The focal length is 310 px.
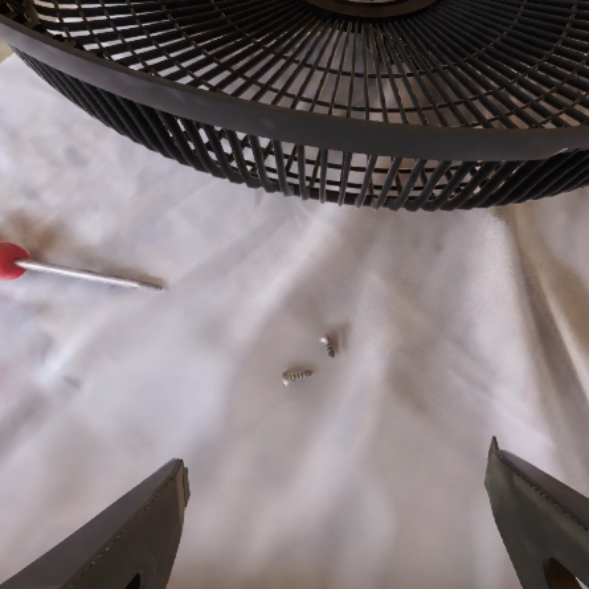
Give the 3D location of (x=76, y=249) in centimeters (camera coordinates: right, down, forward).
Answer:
(-11.2, -2.6, 17.1)

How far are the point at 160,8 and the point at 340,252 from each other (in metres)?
0.178

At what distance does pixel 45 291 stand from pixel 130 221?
0.169 ft

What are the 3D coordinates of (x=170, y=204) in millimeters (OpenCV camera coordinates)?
(-67, -52, 174)

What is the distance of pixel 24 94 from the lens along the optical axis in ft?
0.688

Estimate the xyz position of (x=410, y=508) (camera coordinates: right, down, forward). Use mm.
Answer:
(46, 80, 124)

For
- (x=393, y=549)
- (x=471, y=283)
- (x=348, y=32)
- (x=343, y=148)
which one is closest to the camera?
(x=343, y=148)

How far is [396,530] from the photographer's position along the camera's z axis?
0.402 feet

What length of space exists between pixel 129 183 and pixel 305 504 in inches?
7.19

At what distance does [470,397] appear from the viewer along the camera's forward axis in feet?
0.430

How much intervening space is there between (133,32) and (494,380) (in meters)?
0.251

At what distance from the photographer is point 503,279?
13.7cm

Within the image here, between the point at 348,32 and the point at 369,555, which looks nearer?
the point at 369,555

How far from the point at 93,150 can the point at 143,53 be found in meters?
0.066

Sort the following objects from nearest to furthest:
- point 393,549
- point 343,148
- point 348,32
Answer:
point 343,148 < point 393,549 < point 348,32

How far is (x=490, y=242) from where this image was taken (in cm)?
14.3

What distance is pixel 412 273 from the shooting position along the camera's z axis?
0.487 ft

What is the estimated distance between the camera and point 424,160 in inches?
3.09

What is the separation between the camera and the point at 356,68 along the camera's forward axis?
191mm

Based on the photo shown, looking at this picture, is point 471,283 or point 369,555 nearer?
point 369,555

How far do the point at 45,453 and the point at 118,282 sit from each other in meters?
0.074

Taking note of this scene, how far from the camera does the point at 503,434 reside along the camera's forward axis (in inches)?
4.95

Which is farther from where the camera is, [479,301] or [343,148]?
[479,301]
